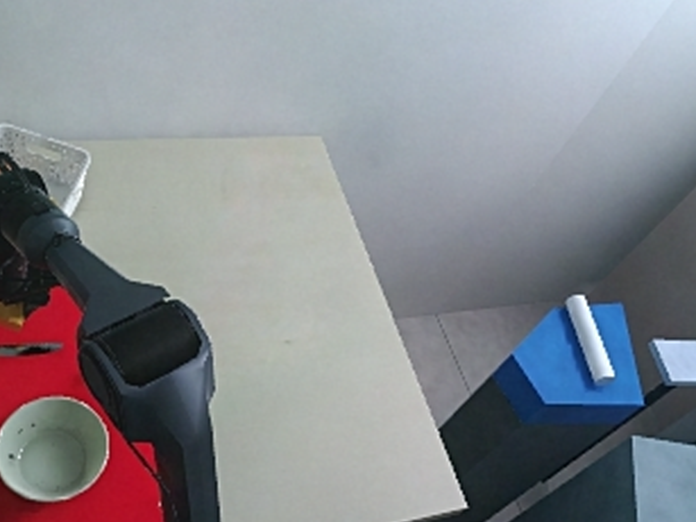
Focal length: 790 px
is the white cylinder at (x=606, y=373) behind the spot at (x=182, y=21) depth-wise
A: Yes
B: No
A: Yes

Please tell me the depth of the spot at (x=370, y=500) as seen from the camera.
A: 1534 mm
B: 1075 mm
B: 1075 mm

Checking: how far is the bowl at (x=28, y=441) from my camera right now?
A: 5528 mm
B: 1717 mm
C: 3081 mm
D: 957 mm
D: 957 mm

Compute the depth of the spot at (x=241, y=502) in camera coordinates.
A: 648 mm
B: 414 mm
C: 264 mm
D: 1015 mm
D: 1015 mm

